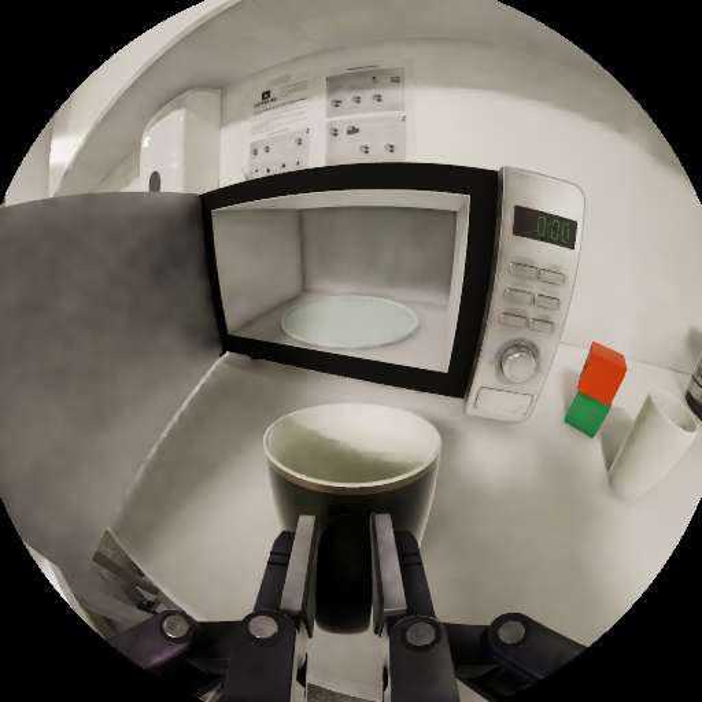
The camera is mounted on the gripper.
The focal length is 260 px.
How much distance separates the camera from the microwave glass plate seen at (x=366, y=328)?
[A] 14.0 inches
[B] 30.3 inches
A
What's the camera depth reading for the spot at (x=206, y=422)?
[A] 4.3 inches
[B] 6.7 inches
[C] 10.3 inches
C
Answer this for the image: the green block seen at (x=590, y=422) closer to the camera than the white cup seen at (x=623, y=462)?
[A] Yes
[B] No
B
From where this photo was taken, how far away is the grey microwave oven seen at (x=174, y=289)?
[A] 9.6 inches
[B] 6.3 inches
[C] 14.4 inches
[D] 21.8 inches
A
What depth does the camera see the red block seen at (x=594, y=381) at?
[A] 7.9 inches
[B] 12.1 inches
A
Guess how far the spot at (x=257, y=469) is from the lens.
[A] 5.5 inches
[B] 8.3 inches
B
